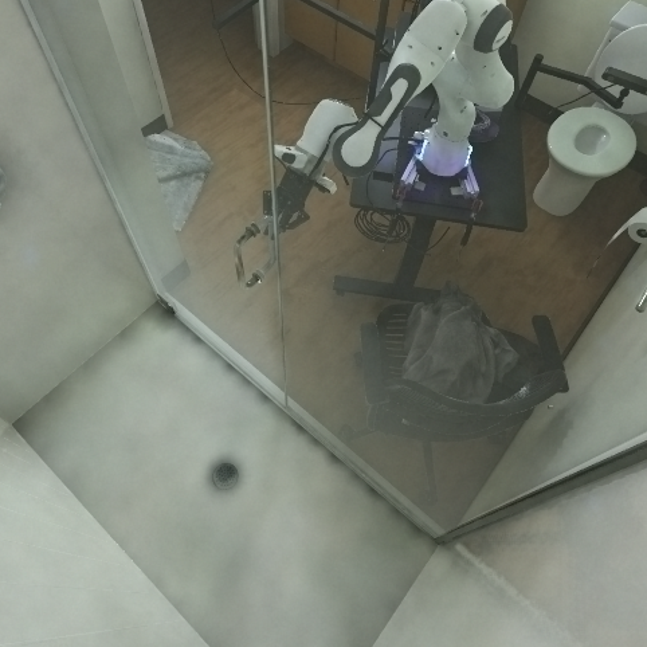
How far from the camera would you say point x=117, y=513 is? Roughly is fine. approximately 2.0 meters
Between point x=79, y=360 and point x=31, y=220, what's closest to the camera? point x=31, y=220
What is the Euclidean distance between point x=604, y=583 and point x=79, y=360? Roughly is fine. approximately 2.1 meters
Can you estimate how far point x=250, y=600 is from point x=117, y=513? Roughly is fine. approximately 0.6 meters
